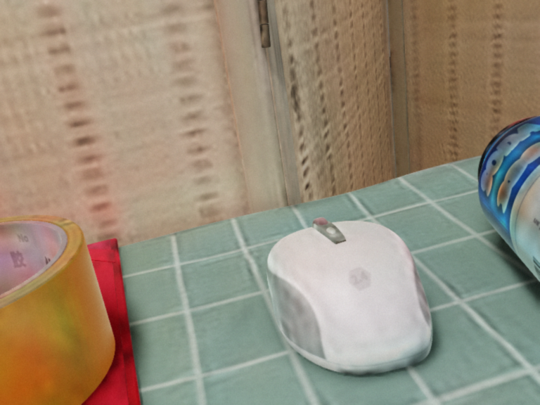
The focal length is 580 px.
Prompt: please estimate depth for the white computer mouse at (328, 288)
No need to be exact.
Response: 22 cm

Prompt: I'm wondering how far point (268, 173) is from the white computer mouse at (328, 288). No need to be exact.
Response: 18 cm

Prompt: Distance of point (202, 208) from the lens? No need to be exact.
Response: 38 cm

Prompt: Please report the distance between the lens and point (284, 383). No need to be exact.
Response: 22 cm

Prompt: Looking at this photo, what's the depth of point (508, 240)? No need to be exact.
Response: 25 cm

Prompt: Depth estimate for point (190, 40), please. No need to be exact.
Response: 34 cm

